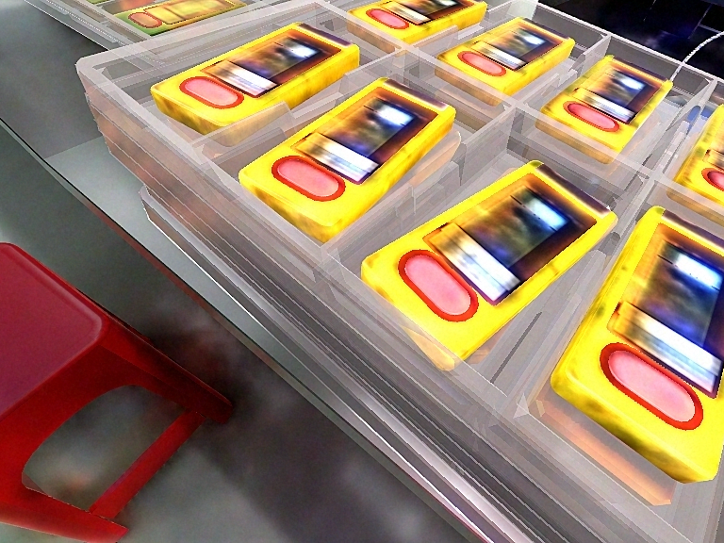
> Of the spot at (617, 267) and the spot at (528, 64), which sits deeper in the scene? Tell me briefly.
I think the spot at (528, 64).
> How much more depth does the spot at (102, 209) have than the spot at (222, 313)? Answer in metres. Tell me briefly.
Close to 0.050 meters.
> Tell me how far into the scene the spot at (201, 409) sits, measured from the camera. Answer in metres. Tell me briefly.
Close to 0.883 meters.
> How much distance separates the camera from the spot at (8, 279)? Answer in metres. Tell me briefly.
It's about 0.648 meters away.
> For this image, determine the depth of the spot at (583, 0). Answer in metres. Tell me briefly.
0.525 meters or so.
